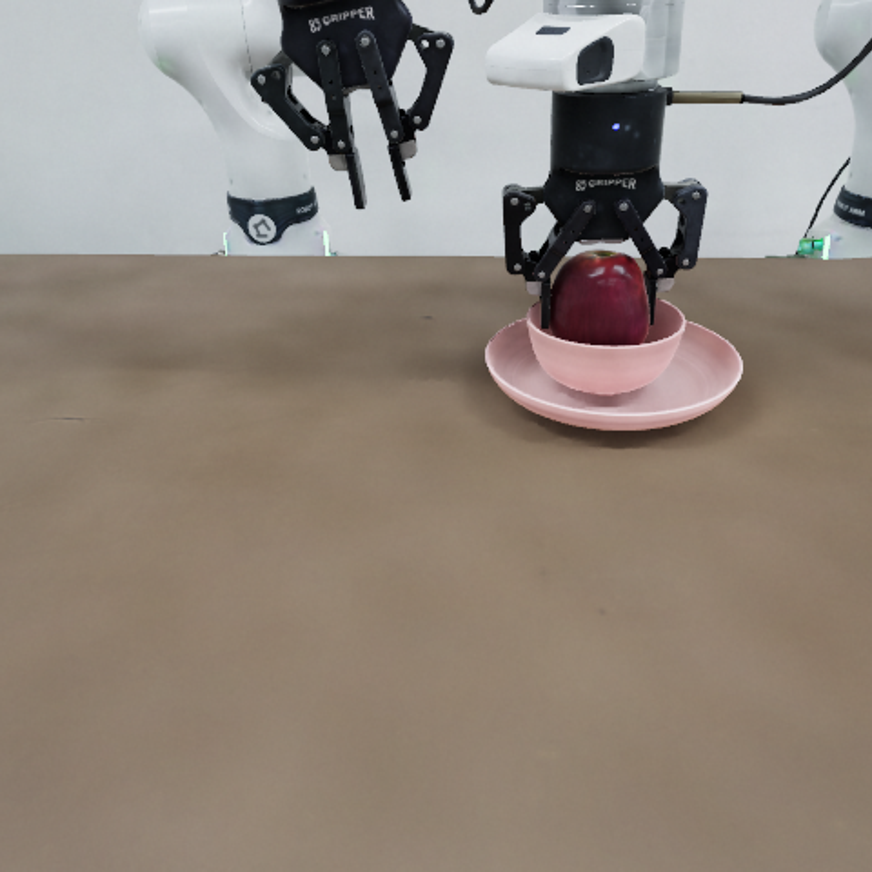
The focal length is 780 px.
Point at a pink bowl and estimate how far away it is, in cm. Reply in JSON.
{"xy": [598, 378], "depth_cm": 56.7}
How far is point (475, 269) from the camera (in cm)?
88.7
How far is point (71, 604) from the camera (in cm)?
42.4
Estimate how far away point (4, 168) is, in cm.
156.8
